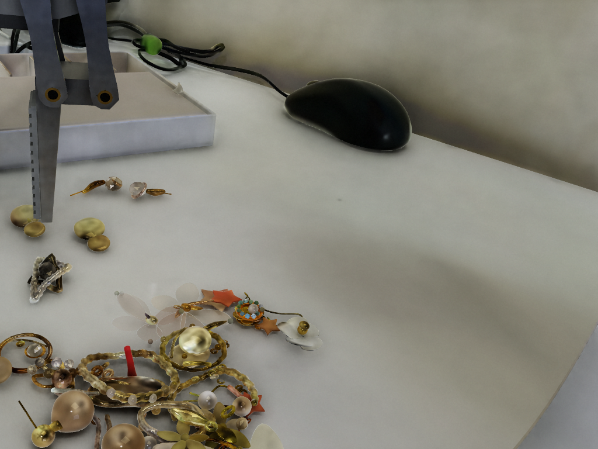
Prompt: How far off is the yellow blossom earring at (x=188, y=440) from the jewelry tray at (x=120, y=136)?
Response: About 0.250 m.

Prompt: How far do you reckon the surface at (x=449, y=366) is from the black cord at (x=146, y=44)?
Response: About 0.429 m.

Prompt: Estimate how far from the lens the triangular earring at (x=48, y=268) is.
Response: About 0.289 m.

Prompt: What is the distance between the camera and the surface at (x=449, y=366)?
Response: About 0.289 m.

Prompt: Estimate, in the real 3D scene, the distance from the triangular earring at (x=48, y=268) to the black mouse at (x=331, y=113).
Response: About 0.284 m.

